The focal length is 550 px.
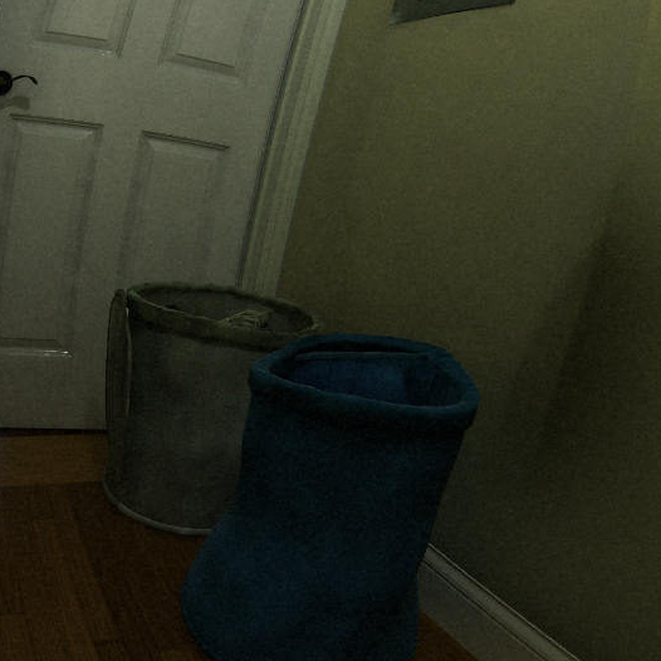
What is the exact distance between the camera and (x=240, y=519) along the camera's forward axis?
0.788 meters

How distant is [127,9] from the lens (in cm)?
121.1

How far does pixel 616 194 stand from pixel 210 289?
100.2cm

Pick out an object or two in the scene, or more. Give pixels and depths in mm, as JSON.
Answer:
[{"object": "blue hamper", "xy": [311, 500], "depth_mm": 704}]

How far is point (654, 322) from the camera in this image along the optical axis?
699 mm

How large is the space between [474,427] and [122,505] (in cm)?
76.9

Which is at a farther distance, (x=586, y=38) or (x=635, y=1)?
(x=586, y=38)

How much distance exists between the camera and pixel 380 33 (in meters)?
1.263

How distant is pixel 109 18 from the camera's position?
3.909 feet

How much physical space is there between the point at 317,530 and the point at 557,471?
1.305ft

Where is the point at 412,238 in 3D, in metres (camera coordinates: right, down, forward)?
(0.168, -0.192, 1.126)

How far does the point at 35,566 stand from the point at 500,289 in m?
0.997

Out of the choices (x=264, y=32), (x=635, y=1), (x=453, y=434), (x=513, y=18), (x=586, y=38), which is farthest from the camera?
(x=264, y=32)

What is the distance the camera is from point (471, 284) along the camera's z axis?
990 mm

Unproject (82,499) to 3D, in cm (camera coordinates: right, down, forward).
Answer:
(-57.3, 36.9, 113.7)

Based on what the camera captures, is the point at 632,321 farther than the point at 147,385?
No

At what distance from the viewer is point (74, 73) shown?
119.7 centimetres

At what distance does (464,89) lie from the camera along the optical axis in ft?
3.376
